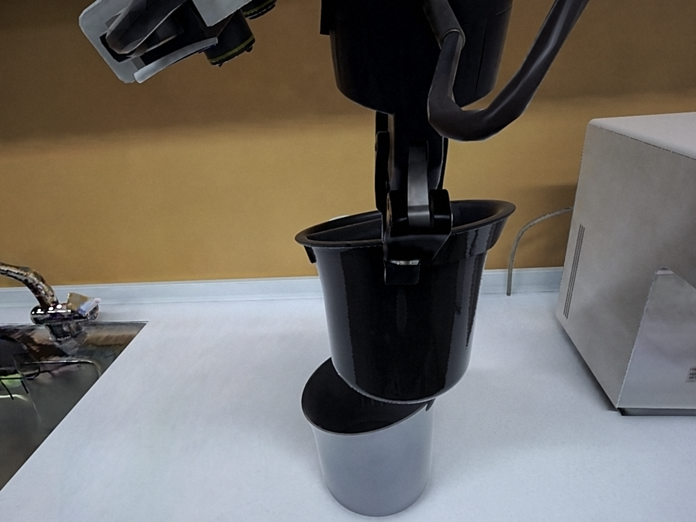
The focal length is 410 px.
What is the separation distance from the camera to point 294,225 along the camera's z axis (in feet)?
2.98

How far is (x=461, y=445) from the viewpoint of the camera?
1.890 feet

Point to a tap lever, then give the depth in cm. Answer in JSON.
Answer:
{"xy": [74, 300], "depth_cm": 83.2}

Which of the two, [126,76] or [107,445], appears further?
[107,445]

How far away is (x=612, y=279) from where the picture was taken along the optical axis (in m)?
0.58

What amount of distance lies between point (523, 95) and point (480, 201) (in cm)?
31.1

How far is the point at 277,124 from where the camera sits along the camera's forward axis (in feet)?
2.67

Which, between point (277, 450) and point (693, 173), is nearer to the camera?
point (693, 173)

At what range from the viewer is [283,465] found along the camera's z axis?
1.871 ft

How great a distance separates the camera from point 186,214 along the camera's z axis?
91.5 centimetres

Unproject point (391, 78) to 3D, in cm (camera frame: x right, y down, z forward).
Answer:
(1.6, -6.9, 15.6)

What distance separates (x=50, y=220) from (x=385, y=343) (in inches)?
37.94

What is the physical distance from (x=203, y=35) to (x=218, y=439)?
62.2cm

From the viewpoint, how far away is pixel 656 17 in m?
0.69

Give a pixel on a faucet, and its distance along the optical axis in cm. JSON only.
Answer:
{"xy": [56, 315], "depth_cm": 87.5}

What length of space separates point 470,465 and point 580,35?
28.32 inches

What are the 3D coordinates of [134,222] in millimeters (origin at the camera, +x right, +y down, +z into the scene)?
(-483, -87, 933)

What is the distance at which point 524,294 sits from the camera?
90.2 centimetres

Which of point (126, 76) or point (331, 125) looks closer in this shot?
point (126, 76)
